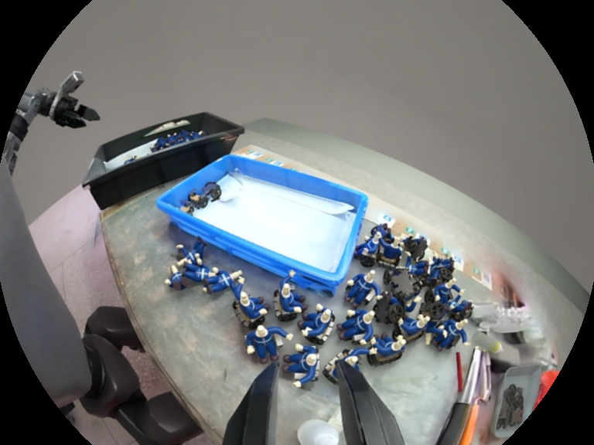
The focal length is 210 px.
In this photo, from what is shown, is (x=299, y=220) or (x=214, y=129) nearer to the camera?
(x=299, y=220)

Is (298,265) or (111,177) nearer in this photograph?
(298,265)

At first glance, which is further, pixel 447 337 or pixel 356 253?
pixel 356 253

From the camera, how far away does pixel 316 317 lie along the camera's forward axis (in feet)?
0.754

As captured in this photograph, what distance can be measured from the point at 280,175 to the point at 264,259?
0.251 meters

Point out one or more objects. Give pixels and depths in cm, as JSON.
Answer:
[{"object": "blue tray", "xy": [233, 242], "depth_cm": 28.1}, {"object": "blue figurine", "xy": [194, 273], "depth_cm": 27.4}, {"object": "toy", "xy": [433, 312], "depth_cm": 23.0}]

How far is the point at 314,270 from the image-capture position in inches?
10.12

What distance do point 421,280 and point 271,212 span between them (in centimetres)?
31.0

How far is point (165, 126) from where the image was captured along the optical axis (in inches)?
23.82

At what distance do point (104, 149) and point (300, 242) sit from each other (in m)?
0.755

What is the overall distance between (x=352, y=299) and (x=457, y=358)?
0.205 m

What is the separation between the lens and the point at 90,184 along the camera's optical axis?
301 millimetres

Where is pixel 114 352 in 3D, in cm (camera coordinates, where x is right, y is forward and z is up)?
(-31.1, 20.8, -22.3)

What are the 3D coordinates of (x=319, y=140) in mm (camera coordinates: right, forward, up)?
(91, 789, 327)

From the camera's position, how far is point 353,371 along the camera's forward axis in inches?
2.77

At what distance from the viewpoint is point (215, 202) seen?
431 millimetres

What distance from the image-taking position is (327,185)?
423mm

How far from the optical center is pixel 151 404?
17.7cm
